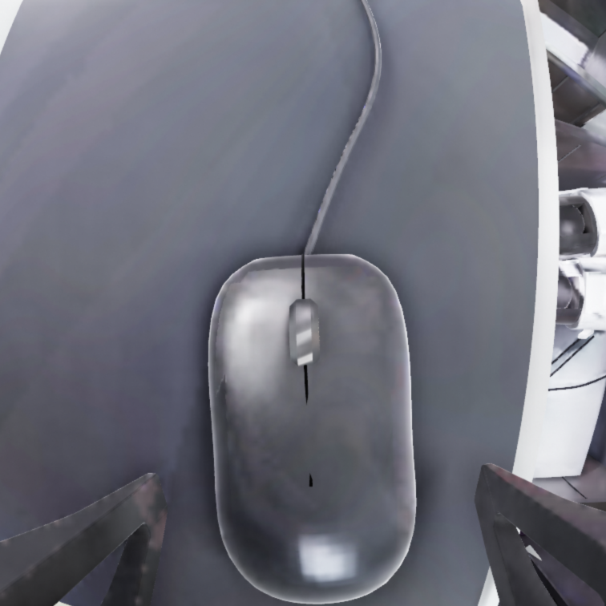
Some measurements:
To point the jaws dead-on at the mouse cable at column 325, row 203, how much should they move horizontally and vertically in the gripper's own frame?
Right 0.2 centimeters, then up 7.3 centimeters

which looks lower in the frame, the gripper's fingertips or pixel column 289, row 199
The gripper's fingertips

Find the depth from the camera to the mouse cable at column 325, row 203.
12.4 centimeters

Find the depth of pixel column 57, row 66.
12.8 centimeters

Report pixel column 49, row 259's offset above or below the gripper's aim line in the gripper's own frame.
Up 5.8 centimeters

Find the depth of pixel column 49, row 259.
12.9 centimeters

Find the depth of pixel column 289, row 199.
12.9 centimeters

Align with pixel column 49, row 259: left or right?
Left

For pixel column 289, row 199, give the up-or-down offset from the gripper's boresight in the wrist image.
Up 7.4 centimeters

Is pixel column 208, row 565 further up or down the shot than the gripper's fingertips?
Down

